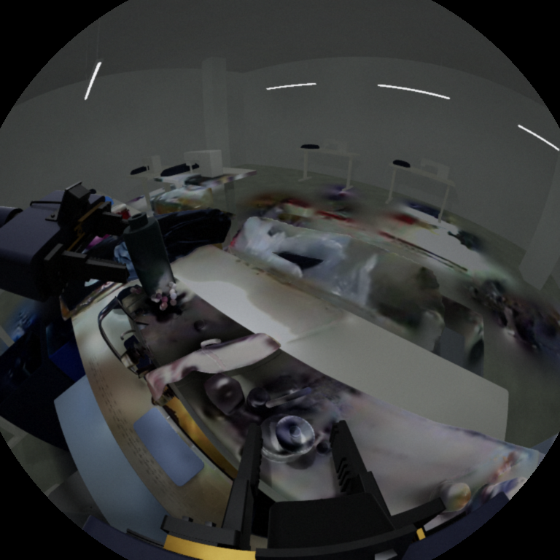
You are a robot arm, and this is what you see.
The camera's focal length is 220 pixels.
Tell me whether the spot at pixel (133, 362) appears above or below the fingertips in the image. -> Above.
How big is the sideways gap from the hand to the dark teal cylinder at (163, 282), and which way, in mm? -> Left: 121 mm.
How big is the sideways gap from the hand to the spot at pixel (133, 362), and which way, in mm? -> Left: 141 mm.
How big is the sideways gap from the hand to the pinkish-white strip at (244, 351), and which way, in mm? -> Left: 36 mm.
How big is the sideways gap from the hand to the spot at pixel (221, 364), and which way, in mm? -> Left: 53 mm.
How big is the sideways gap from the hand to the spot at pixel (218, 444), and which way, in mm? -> Left: 53 mm.
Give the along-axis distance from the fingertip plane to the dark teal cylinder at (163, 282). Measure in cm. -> 10.4 cm.
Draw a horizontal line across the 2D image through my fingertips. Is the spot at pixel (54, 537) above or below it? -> Below.
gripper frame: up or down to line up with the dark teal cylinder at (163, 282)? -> Up.
